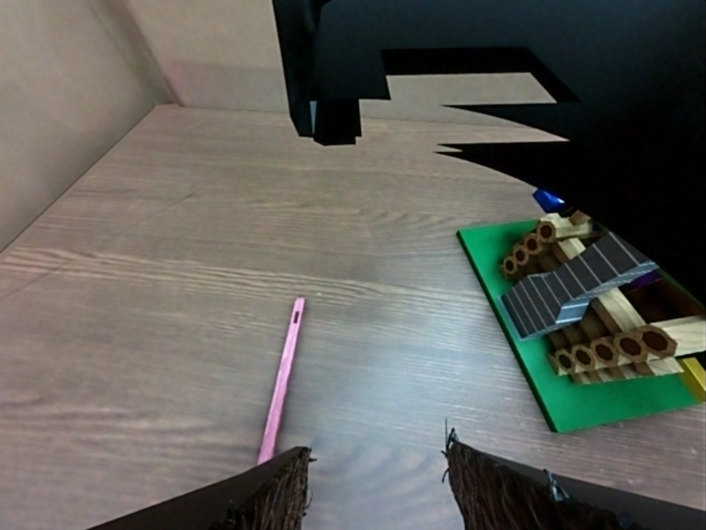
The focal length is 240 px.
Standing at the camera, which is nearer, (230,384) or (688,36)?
(688,36)

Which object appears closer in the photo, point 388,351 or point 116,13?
point 388,351

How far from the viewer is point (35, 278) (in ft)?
0.985

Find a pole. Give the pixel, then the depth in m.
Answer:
[293, 330], 0.257 m

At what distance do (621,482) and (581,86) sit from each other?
339 millimetres

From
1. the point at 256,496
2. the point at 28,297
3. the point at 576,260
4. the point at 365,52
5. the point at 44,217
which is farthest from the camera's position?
the point at 44,217

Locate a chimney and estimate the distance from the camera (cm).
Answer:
[564,296], 19.7 cm

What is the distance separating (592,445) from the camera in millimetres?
213

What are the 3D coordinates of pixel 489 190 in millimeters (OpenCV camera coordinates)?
(216, -117, 382)

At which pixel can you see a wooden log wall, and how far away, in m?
(670, 336), 0.147 m

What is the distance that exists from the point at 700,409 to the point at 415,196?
366 mm

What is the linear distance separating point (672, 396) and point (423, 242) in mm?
273

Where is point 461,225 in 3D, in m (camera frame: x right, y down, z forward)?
(0.156, -0.056, 0.345)

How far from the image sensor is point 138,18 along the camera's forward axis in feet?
1.314

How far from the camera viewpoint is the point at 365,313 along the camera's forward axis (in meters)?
0.277

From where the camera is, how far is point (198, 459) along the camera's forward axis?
0.208 metres

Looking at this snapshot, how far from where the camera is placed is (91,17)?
39.2 centimetres

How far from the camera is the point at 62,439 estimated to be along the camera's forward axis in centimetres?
21.6

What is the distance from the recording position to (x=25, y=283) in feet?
0.972

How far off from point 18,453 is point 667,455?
565 millimetres
